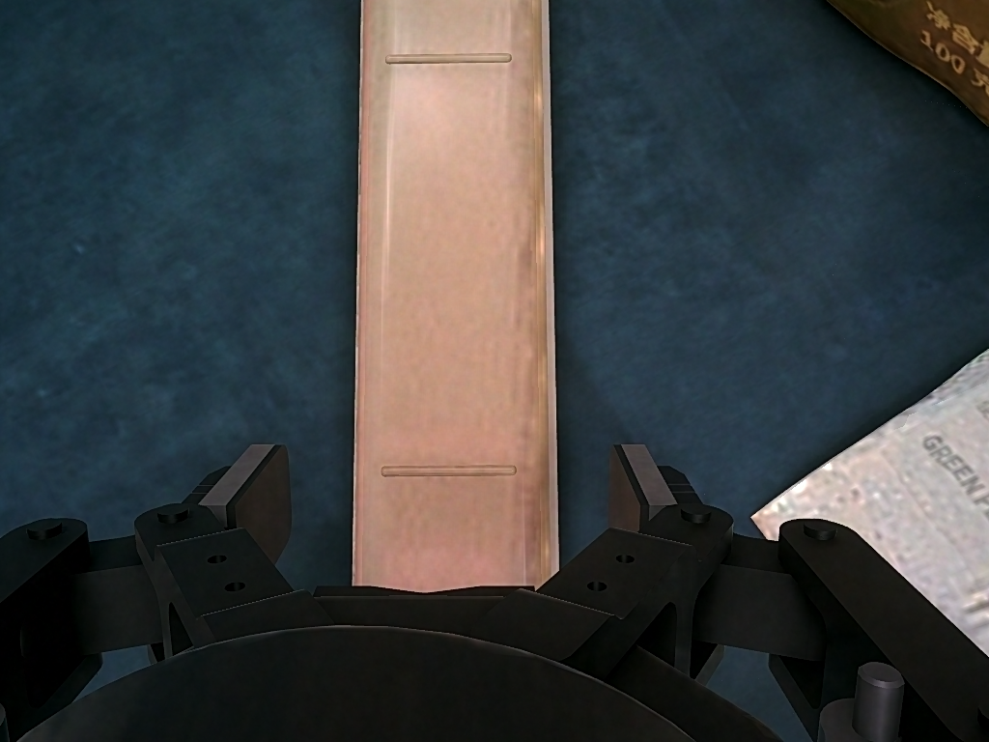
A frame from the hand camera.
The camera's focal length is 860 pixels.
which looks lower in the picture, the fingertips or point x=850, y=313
the fingertips

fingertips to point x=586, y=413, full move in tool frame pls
3.3 cm to the right, 0.8 cm up, 3.0 cm forward

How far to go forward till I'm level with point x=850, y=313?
3.9 cm

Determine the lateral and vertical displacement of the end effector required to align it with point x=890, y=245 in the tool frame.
11.2 cm to the right, 4.8 cm up

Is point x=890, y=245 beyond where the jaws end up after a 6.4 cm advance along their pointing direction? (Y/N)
N

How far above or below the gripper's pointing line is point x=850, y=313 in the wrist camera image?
3.2 cm up

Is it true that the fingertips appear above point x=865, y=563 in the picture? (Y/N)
Y

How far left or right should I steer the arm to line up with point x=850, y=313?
10.0 cm to the right

